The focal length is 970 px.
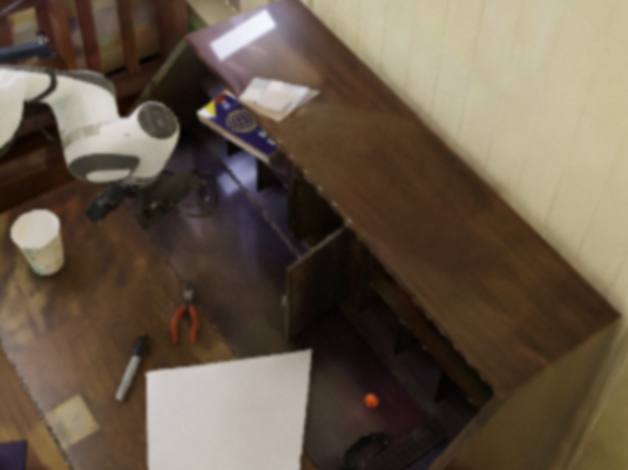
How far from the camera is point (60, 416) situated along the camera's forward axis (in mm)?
1780

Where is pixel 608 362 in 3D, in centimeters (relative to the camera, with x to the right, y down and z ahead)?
(53.9, 23.5, 175.1)

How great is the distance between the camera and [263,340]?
6.123ft

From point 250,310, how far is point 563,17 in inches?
32.97

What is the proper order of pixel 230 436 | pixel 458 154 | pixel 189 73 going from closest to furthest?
1. pixel 230 436
2. pixel 458 154
3. pixel 189 73

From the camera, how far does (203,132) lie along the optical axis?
7.158 ft

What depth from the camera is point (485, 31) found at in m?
1.62

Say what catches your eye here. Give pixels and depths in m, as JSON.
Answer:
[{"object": "small cabinet door", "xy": [310, 290], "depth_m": 1.794}, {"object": "paper cup", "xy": [44, 257], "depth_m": 1.898}, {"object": "folded papers", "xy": [263, 98], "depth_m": 1.891}, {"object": "white paper", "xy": [199, 422], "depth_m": 1.767}]

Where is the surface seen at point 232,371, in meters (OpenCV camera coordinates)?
(-0.147, 0.249, 1.824)

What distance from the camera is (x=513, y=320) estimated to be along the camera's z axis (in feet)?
5.25

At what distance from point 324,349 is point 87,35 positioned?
114.4 centimetres

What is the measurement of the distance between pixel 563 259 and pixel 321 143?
19.73 inches

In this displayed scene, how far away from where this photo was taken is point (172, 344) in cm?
186.2

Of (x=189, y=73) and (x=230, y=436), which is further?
(x=189, y=73)

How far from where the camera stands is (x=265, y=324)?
1.89 meters

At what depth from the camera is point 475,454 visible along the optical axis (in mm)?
1622

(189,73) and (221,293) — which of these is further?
(189,73)

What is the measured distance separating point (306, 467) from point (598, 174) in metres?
0.71
